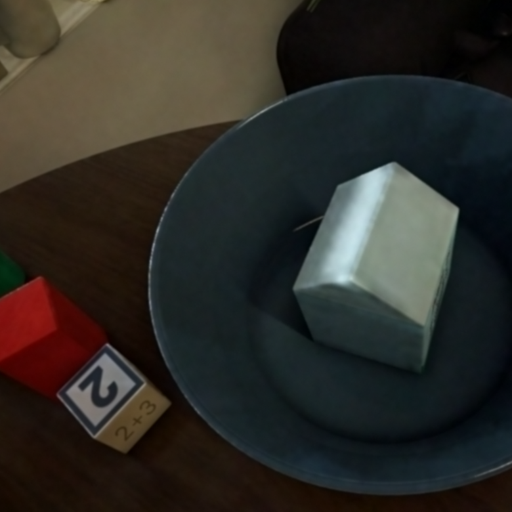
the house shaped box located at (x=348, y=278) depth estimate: 181 mm
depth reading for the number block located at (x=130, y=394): 227 mm
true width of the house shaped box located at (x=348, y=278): 57 mm
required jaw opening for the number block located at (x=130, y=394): 41 mm
